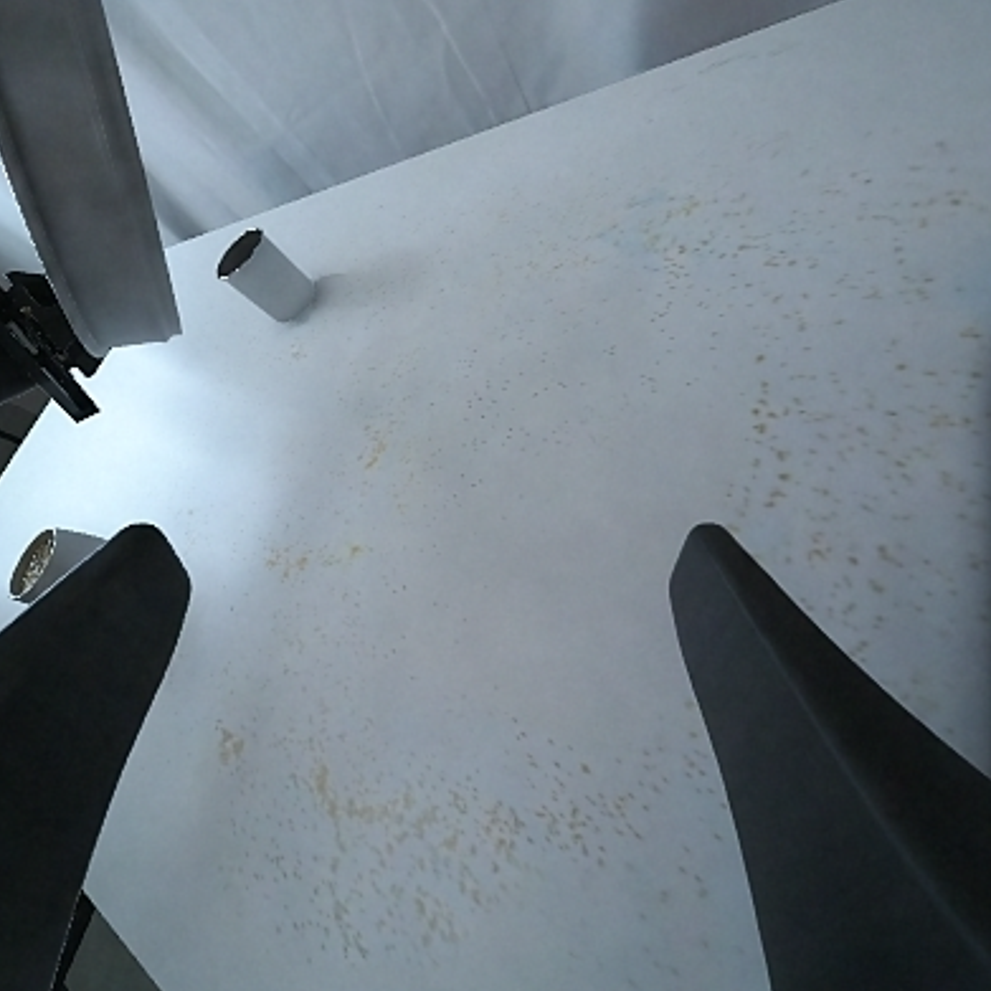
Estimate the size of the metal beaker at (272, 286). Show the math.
Actual span ≈ 10.4 cm
Endpoints: (230, 244), (300, 314)
Span in pixels = √((300 - 230)² + (314 - 244)²) = 99 px
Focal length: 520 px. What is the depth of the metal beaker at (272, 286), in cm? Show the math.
Distance = focal length · actual span / span in pixels = 520 · 10.4 / 99 = 54.6 cm
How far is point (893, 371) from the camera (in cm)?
24.9
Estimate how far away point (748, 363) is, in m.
0.288
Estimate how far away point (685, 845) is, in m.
0.210
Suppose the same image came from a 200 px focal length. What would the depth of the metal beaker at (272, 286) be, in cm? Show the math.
Distance = focal length · actual span / span in pixels = 200 · 10.4 / 99 = 21.0 cm
